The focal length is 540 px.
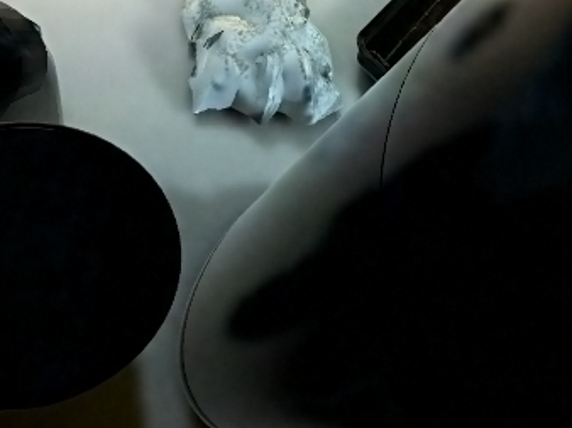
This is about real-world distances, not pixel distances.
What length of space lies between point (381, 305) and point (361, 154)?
0.045 m

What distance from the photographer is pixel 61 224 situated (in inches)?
6.88

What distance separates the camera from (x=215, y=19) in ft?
1.359

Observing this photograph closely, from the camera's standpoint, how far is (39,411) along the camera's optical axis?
33.1 centimetres

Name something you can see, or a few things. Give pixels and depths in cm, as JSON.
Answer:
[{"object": "crumpled white bag", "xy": [291, 70], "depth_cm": 40.9}, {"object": "black disc", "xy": [49, 276], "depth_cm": 17.0}]

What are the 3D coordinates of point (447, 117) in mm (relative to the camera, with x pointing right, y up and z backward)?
(36, 21, -114)

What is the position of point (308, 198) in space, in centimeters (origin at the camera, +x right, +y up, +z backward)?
(0.9, 0.5, -18.9)

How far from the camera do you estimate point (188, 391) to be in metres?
0.345

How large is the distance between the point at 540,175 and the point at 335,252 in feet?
0.250

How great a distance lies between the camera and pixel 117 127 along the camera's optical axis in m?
0.394

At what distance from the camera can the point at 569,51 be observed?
0.083 meters

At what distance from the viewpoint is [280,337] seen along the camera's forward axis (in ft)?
0.652

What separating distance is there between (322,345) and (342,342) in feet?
0.044

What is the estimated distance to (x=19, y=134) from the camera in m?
0.178
